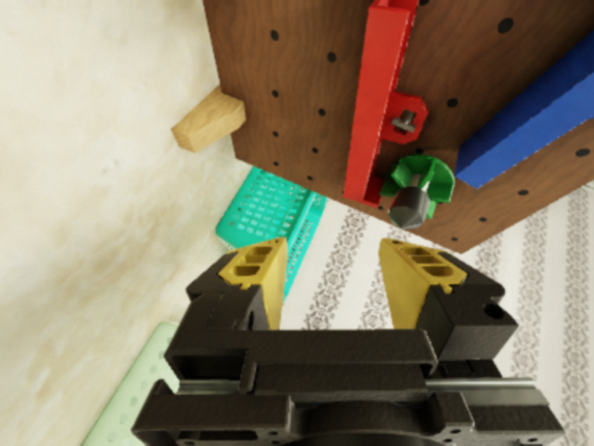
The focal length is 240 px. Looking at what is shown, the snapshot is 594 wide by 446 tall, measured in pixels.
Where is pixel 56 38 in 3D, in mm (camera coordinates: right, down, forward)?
(-103, -80, 116)

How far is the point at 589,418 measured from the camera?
0.54 m

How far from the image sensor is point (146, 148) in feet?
0.60

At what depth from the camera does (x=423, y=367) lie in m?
0.06

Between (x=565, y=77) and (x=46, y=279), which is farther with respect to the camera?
(x=46, y=279)

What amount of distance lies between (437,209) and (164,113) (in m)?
0.23

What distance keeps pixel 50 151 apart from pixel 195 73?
111 millimetres

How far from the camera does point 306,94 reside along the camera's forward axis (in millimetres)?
182

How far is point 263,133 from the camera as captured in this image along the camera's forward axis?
0.773 ft

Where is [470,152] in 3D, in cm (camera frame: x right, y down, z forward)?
(10.8, -4.3, 14.0)

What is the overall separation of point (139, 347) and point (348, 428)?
0.986 feet

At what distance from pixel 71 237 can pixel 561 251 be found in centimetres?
108.6

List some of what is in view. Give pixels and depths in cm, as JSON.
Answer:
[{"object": "grey peg", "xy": [413, 216], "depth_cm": 16.3}, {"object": "blue gutter", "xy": [566, 94], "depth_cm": 9.1}, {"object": "red elongated bar", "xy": [383, 108], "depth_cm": 13.2}]

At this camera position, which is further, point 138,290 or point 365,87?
point 138,290

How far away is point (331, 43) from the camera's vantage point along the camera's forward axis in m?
0.15

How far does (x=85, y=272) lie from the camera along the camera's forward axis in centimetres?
17.8

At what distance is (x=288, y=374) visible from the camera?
5.9 cm

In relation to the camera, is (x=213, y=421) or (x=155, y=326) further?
(x=155, y=326)
